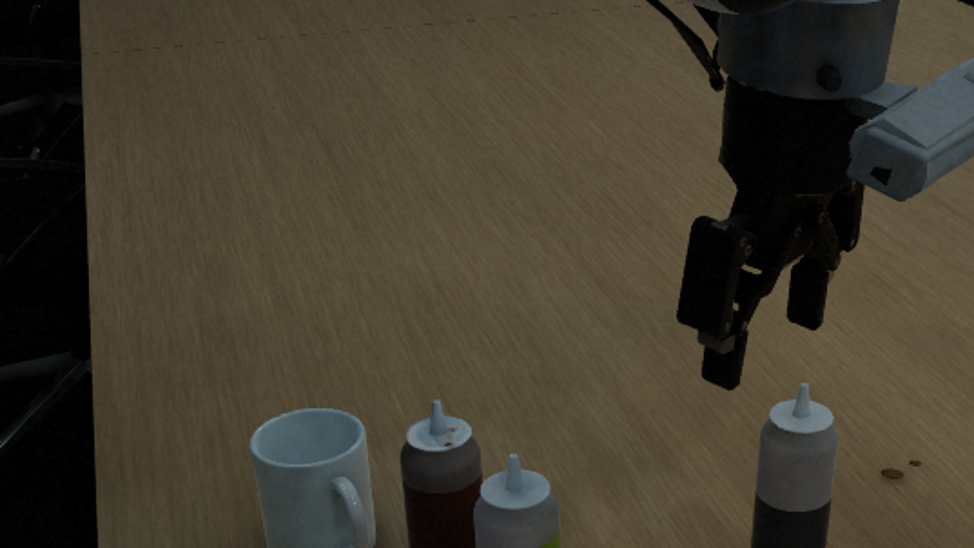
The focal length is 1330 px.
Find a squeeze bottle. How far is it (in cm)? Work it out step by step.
Position in the image: (777, 539)
Endpoints: (753, 525), (826, 533)
Apparent size = √((826 − 753)² + (533 − 525)²) = 73 px
Real size ≈ 4.6 cm
Distance = focal length × real size / apparent size = 1330 × 4.6 / 73 = 83.8 cm
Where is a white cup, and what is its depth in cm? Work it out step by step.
Position in the image: (314, 498)
Endpoints: (259, 497), (370, 486)
Apparent size = √((370 − 259)² + (497 − 486)²) = 112 px
Real size ≈ 7.3 cm
Distance = focal length × real size / apparent size = 1330 × 7.3 / 112 = 86.7 cm
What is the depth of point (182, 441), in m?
1.063
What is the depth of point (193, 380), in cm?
115.2
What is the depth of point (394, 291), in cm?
131.0
